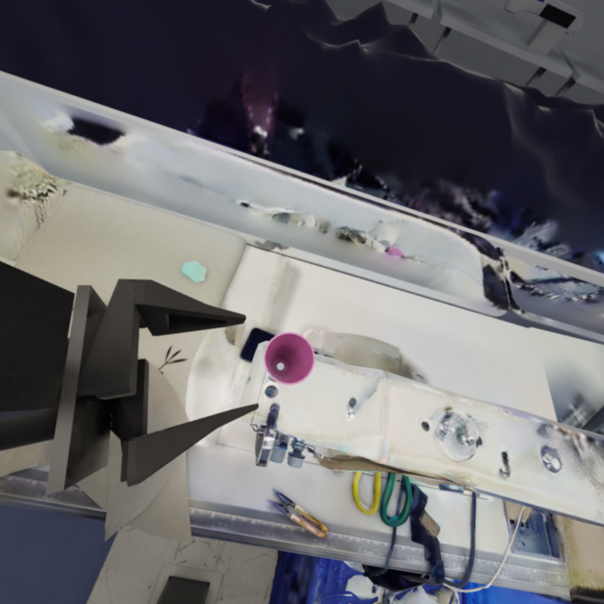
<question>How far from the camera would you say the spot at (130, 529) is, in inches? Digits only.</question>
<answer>27.3</answer>
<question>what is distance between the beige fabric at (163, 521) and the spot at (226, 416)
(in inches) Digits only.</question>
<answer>14.9</answer>
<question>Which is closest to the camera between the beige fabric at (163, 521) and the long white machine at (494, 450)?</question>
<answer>long white machine</answer>
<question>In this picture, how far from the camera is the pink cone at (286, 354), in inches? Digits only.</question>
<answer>8.2</answer>
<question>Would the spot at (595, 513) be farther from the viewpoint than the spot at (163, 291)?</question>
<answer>Yes.</answer>
